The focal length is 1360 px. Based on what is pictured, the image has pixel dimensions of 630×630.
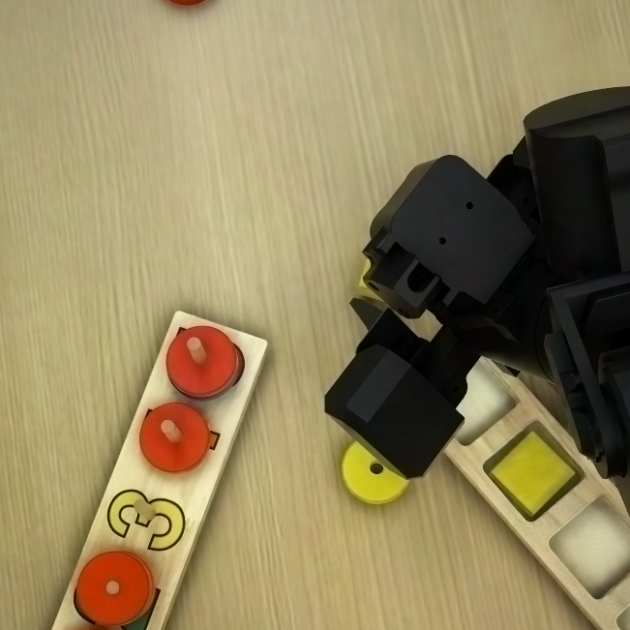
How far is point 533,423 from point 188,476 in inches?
7.22

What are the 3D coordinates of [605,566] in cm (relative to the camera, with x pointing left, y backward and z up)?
(-14.9, -70.1, -13.0)

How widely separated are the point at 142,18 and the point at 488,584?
37.5 centimetres

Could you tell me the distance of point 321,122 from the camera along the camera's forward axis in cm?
77.1

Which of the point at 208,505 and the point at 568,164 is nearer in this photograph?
the point at 568,164

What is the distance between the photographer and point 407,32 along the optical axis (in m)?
0.78

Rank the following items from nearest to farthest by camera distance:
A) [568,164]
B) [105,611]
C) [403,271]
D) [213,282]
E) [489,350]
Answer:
[568,164] < [403,271] < [489,350] < [105,611] < [213,282]

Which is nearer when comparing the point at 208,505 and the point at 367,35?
the point at 208,505

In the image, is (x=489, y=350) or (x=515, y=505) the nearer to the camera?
(x=489, y=350)

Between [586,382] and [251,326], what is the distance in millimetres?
281

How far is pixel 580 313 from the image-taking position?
521 mm

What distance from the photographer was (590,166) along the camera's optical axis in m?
0.51

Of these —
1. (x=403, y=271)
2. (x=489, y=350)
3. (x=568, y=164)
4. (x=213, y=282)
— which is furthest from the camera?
(x=213, y=282)

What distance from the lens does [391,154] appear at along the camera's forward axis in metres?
0.77

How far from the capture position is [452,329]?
637mm

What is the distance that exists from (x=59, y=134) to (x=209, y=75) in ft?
0.30

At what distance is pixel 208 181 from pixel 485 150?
0.16 meters

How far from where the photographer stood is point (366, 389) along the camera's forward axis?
61.8 cm

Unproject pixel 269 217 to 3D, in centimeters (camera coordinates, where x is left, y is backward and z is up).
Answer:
(2.5, -75.9, 5.4)

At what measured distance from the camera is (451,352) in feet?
2.09

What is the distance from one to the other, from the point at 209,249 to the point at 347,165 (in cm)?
9.1

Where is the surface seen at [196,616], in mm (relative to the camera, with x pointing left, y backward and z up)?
(61, -707, -157)

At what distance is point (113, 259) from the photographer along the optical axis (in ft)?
2.48
